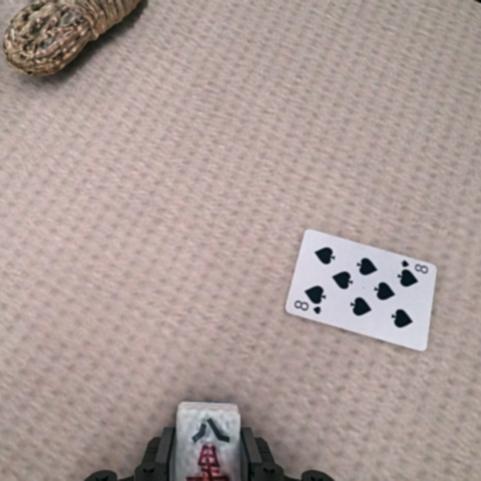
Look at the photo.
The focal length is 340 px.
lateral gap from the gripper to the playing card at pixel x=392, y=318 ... 4.5 inches right.
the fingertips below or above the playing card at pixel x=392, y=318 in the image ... Below.
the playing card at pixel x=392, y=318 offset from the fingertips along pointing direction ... 0.9 inches.
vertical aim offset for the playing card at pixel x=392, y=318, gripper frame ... 2.6 inches up.
